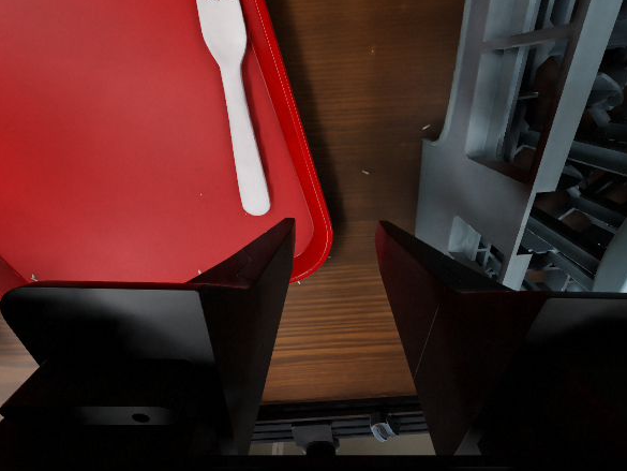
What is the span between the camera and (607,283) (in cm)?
11.0

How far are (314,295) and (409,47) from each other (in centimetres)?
21.9

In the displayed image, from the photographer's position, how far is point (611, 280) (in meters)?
0.11

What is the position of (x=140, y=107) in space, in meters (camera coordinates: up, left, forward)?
(0.087, 0.114, 0.174)

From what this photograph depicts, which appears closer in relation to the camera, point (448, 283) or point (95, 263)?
point (448, 283)

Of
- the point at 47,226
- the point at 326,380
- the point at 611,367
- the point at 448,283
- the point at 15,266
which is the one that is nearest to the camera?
the point at 611,367

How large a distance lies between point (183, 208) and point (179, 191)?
0.58 inches

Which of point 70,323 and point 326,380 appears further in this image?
point 326,380

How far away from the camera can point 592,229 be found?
8.05 inches

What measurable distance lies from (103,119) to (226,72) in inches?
3.72

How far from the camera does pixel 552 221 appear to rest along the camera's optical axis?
0.530 feet

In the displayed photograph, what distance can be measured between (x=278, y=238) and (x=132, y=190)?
0.18 m

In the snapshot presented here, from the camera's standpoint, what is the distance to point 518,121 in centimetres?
15.9

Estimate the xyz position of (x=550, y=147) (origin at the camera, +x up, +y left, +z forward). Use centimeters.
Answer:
(3.2, -8.6, 8.8)

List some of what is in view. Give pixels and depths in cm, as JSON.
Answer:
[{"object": "white fork", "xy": [217, 23], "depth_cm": 14.5}]

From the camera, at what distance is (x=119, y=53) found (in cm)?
15.7

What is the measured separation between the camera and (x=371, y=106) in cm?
17.3

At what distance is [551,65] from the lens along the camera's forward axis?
0.16 m
